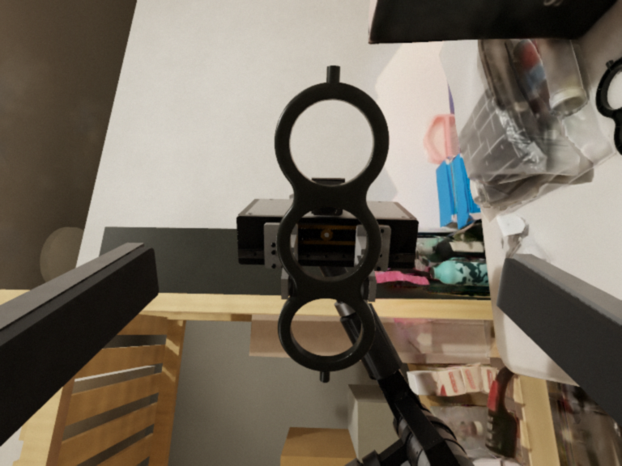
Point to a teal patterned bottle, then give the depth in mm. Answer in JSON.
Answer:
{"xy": [453, 277], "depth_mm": 872}

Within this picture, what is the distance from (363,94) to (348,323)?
0.363 m

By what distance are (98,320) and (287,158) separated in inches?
5.18

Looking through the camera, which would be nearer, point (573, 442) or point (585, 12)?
point (585, 12)

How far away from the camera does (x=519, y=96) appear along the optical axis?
456 millimetres

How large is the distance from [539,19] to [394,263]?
1.150 feet

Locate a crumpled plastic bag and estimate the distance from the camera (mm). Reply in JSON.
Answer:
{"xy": [513, 124], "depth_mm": 422}

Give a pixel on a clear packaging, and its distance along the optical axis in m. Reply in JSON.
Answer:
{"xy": [561, 78], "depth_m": 0.404}

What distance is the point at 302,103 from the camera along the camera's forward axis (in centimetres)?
16.9

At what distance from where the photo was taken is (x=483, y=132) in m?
0.495

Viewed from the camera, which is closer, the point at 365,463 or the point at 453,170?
the point at 365,463

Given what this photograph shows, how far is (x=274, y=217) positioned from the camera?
0.281 m

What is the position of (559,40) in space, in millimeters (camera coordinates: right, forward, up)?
(309, 416, 239)

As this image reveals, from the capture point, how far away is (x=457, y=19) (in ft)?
1.260

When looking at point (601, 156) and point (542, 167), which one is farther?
point (542, 167)

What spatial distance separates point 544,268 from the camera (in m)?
0.070

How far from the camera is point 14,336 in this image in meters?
0.044

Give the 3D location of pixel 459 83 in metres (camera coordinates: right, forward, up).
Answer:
(0.285, 0.641, 0.286)

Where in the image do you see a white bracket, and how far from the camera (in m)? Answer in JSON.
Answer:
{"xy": [510, 243], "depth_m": 0.545}

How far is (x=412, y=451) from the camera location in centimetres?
40.6

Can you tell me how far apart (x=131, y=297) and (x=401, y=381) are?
48.8 cm
